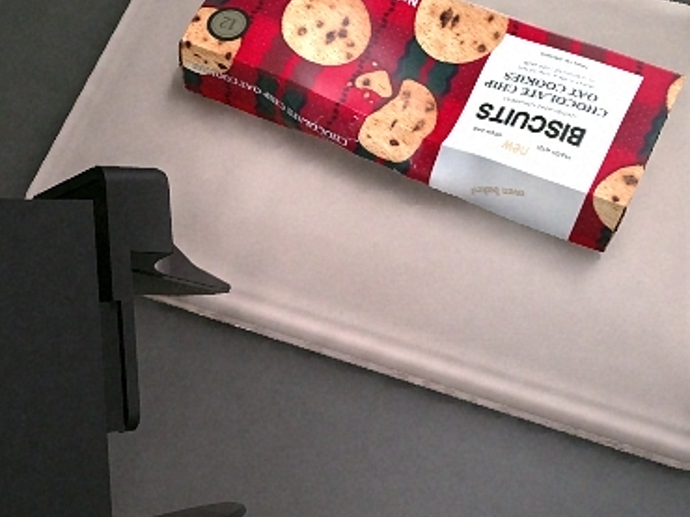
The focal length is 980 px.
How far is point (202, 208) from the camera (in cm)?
50.2
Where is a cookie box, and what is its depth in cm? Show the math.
Pixel: (288, 38)
Edge pixels: (197, 9), (645, 164)
Apparent span = √((645 − 197)² + (164 − 9)²) = 474 px
Actual span ≈ 23.1 cm
Distance from the camera = focal length × actual span ÷ apparent span = 980 × 23.1 ÷ 474 = 47.8 cm
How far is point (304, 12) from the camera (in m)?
0.51
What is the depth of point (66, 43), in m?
0.58
